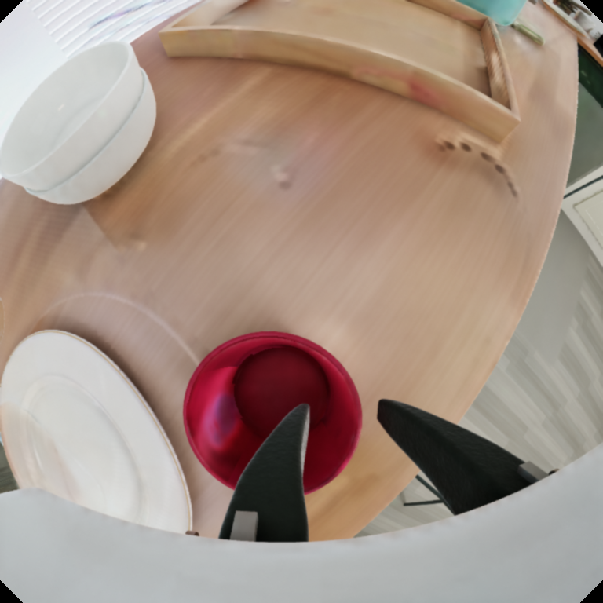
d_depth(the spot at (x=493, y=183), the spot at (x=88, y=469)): 0.046 m
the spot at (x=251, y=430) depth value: 0.189 m
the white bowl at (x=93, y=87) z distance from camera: 0.183 m
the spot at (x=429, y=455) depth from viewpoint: 0.091 m
